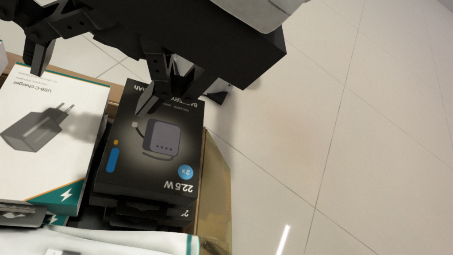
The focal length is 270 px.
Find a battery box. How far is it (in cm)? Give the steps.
Pixel: (146, 161)
Endpoints: (107, 141), (199, 169)
Size in the image = √((199 − 107)² + (169 − 141)²) = 96 px
True size ≈ 9.8 cm
Distance from the camera = focal length × true size / size in the image = 270 × 9.8 / 96 = 27.6 cm
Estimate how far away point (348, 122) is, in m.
0.942
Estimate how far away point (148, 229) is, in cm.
28.8
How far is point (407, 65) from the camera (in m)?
1.513
